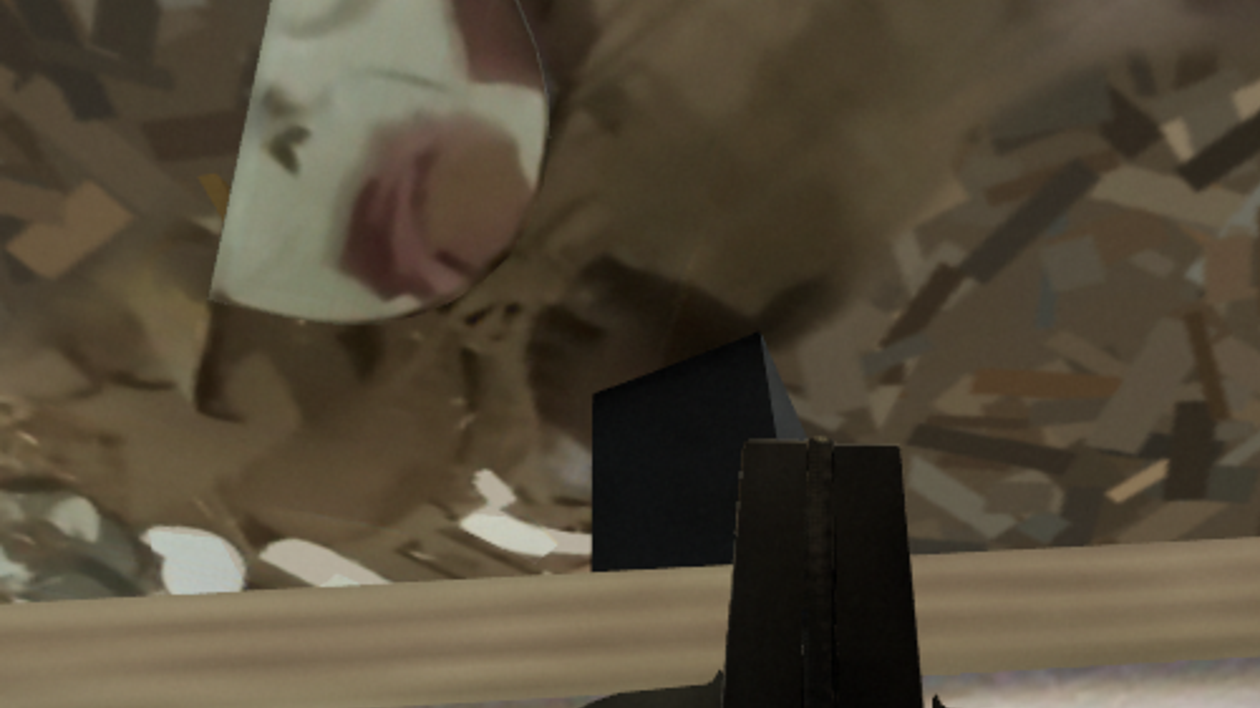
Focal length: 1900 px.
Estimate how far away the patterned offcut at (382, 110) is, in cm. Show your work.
Real size: about 15.8 cm
Opposite edges: (252, 83), (548, 145)
Size in pixels = sqrt((548 - 252)^2 + (145 - 83)^2) = 302 px
Depth = focal length * real size / size in pixels = 1900 * 15.8 / 302 = 99.4 cm
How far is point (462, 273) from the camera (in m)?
1.07
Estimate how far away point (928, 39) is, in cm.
108.3
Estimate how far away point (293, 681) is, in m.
0.16
